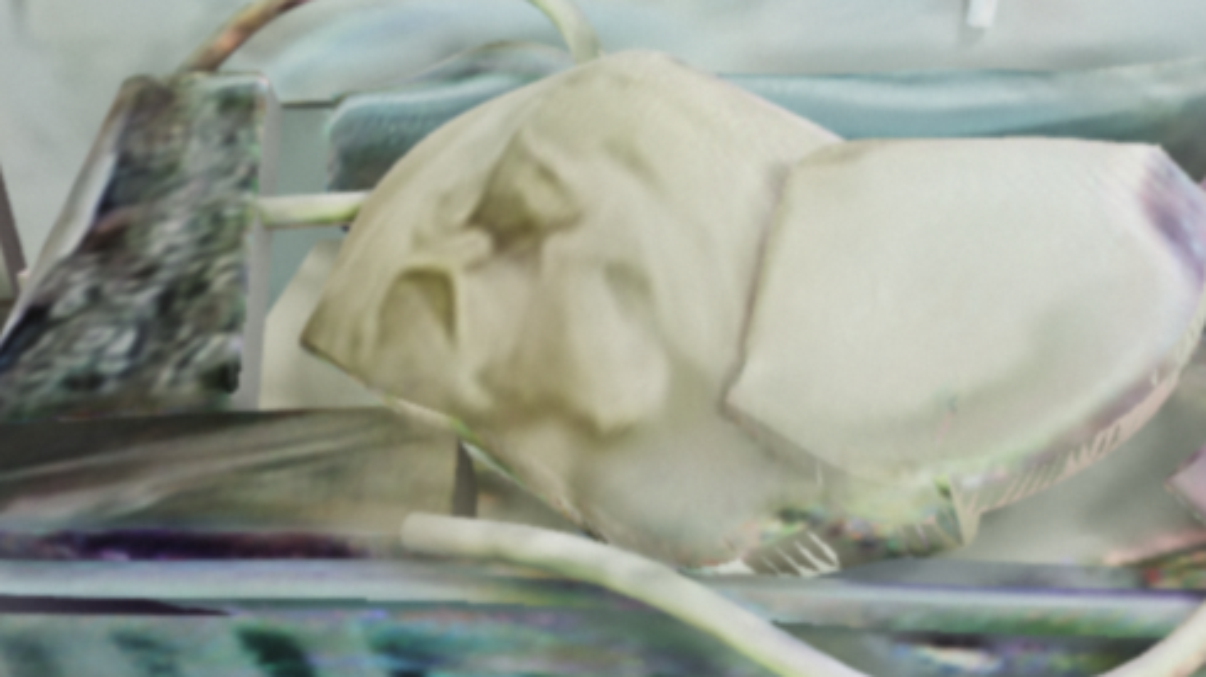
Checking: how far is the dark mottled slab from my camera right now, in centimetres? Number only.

30.7

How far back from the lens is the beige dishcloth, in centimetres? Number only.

24.6

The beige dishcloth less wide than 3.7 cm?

No

